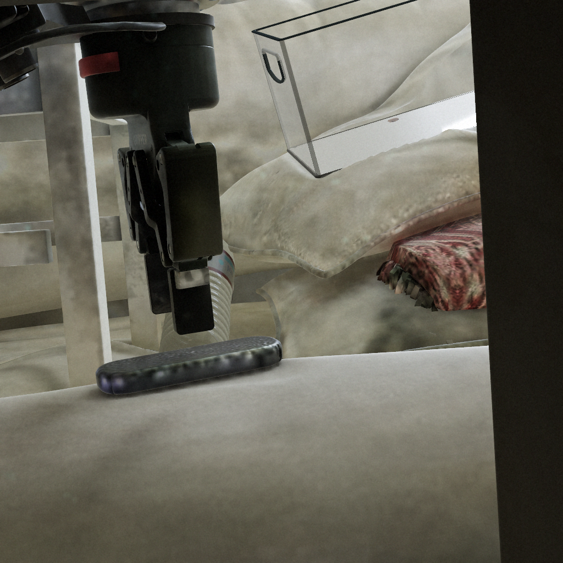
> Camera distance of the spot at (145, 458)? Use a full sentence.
In this image, the depth of the spot at (145, 458) is roughly 43.3 cm.
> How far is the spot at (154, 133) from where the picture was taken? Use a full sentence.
Seen from the camera, the spot at (154, 133) lies at a depth of 46.2 cm.
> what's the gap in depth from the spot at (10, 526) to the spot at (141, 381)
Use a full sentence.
The depth of the spot at (141, 381) minus the depth of the spot at (10, 526) comes out to 9.6 cm.
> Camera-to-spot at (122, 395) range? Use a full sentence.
The distance from the camera to the spot at (122, 395) is 50.1 cm.
